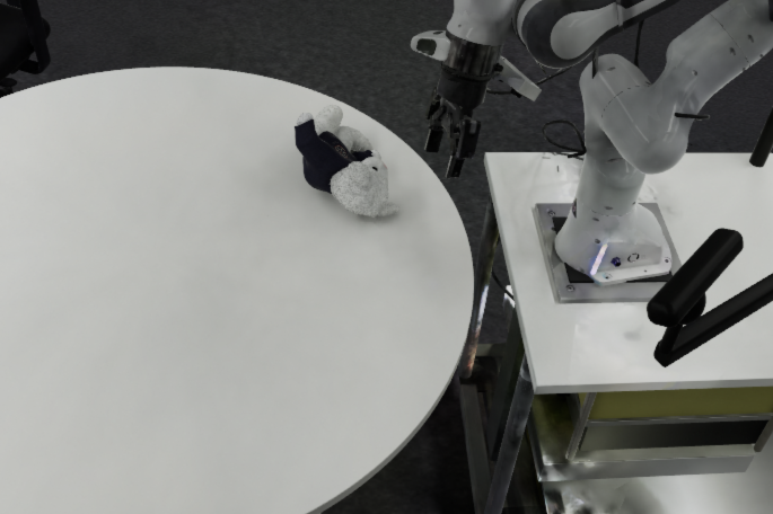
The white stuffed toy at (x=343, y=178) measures 26 cm across.
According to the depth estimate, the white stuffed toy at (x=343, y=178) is 177 cm from the camera.
